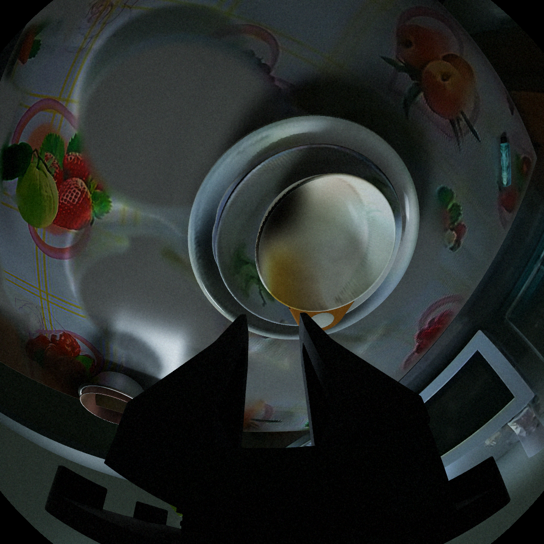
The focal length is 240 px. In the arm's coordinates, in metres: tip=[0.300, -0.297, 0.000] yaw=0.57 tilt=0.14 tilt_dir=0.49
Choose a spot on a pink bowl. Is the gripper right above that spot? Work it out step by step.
Pink bowl: pixel (90, 404)
Where the gripper would land: (261, 268)
Offset right in the picture ≈ -0.279 m
Offset up in the picture ≈ -0.214 m
Picture right, in the arm's axes = (cos(yaw), sin(yaw)) = (cos(0.57), sin(0.57)) = (0.842, 0.540)
Picture up, in the arm's axes = (-sin(yaw), cos(yaw)) = (-0.540, 0.842)
Move = offset right * picture right + offset up * picture up = -0.279 * (0.842, 0.540) + (-0.214) * (-0.540, 0.842) = (-0.119, -0.331) m
Target = tip + move = (0.300, -0.297) + (-0.119, -0.331) = (0.181, -0.628) m
Distance to move = sqrt((-0.119)^2 + (-0.331)^2) = 0.352 m
Lined up (within 0.02 m)? 0.352 >= 0.02, so no
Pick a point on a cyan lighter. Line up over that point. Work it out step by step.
Cyan lighter: pixel (507, 160)
Where the gripper would land: (261, 268)
Offset right in the picture ≈ 0.348 m
Offset up in the picture ≈ 0.109 m
Picture right, in the arm's axes = (cos(yaw), sin(yaw)) = (cos(0.57), sin(0.57)) = (0.842, 0.540)
Picture up, in the arm's axes = (-sin(yaw), cos(yaw)) = (-0.540, 0.842)
Move = offset right * picture right + offset up * picture up = 0.348 * (0.842, 0.540) + 0.109 * (-0.540, 0.842) = (0.234, 0.280) m
Target = tip + move = (0.300, -0.297) + (0.234, 0.280) = (0.534, -0.017) m
Distance to move = sqrt(0.234^2 + 0.280^2) = 0.365 m
Lined up to begin with (within 0.02 m)? 0.365 >= 0.02, so no
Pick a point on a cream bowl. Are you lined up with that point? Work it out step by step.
Cream bowl: pixel (354, 240)
Where the gripper would land: (261, 268)
Offset right in the picture ≈ 0.087 m
Offset up in the picture ≈ 0.000 m
Picture right, in the arm's axes = (cos(yaw), sin(yaw)) = (cos(0.57), sin(0.57)) = (0.842, 0.540)
Picture up, in the arm's axes = (-sin(yaw), cos(yaw)) = (-0.540, 0.842)
Move = offset right * picture right + offset up * picture up = 0.087 * (0.842, 0.540) + 0.000 * (-0.540, 0.842) = (0.073, 0.047) m
Target = tip + move = (0.300, -0.297) + (0.073, 0.047) = (0.373, -0.250) m
Distance to move = sqrt(0.073^2 + 0.047^2) = 0.087 m
Lined up (within 0.02 m)? 0.087 >= 0.02, so no
